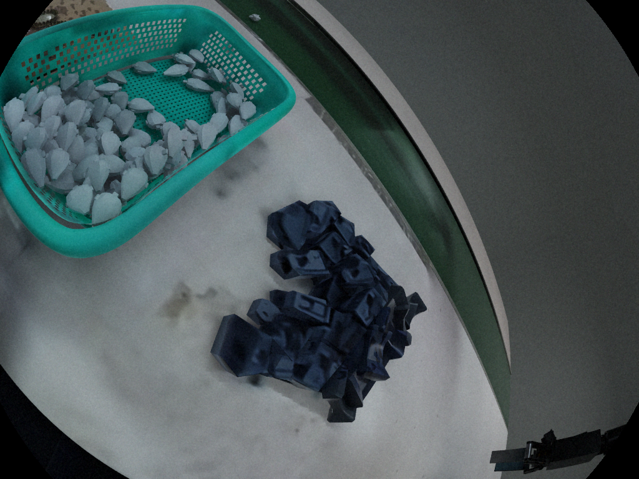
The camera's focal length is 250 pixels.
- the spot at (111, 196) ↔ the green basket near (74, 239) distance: 3.3 centimeters
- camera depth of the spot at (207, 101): 18.4 centimeters
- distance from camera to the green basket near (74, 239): 5.7 centimeters
